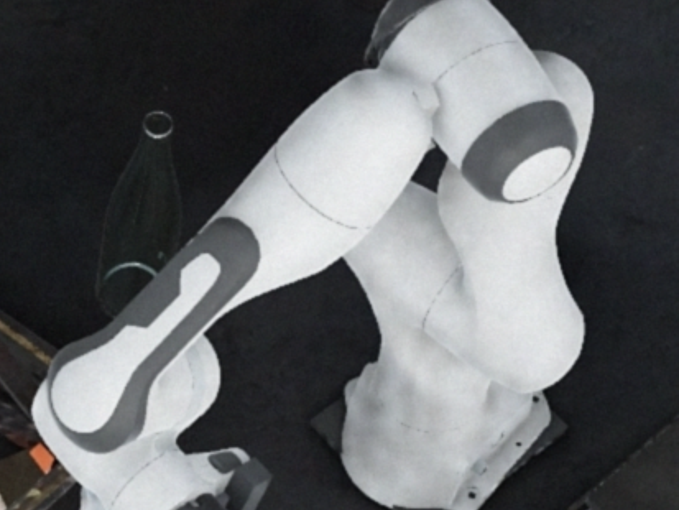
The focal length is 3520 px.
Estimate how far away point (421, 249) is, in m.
3.251
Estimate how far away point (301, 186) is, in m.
2.971
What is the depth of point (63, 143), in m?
3.744
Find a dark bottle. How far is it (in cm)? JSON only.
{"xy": [145, 204], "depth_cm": 344.9}
